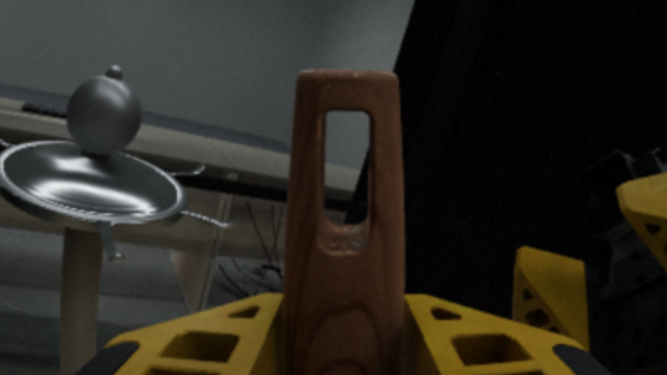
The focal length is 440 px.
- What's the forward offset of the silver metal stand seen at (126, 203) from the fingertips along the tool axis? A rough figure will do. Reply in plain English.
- In the pointing direction, the distance still to close between the jaws and the silver metal stand is 6 centimeters.
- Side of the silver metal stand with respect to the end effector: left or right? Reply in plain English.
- To bring the tool in line with the silver metal stand, nudge it left.
